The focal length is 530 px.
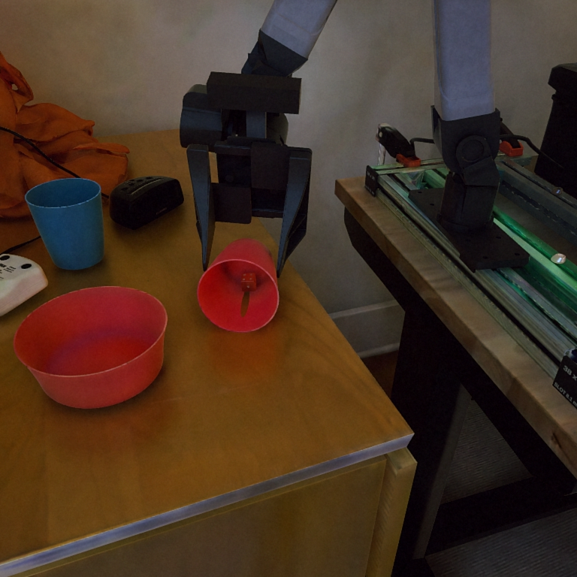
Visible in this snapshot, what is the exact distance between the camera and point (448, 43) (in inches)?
21.36

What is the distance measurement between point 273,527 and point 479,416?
116.0 cm

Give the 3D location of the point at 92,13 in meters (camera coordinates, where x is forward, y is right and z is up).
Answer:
(0.929, -0.342, 0.478)

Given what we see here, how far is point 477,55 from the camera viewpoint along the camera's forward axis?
54.7 cm

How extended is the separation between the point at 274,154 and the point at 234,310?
0.528ft

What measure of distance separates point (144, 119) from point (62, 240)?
56.7 cm

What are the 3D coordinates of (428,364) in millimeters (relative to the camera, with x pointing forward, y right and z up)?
(713, 187, -102)

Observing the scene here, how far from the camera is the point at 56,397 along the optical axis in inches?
16.53

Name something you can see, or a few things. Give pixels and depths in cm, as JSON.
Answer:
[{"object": "red bowl", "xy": [100, 329], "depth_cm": 50.0}, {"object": "pink cup", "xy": [211, 295], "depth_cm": 53.0}, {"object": "blue cup", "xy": [83, 246], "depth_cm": 57.7}]

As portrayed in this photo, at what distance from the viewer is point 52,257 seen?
1.928 feet

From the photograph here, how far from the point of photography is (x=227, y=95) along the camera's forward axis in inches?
20.39

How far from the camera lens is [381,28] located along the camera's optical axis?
112.3 cm

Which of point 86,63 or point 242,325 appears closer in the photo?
point 242,325

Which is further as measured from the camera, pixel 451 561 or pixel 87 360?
pixel 451 561

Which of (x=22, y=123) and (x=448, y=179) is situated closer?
(x=448, y=179)

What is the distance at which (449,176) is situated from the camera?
64.4 centimetres

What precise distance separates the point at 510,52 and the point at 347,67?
1.400ft

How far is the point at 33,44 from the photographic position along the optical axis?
36.33 inches
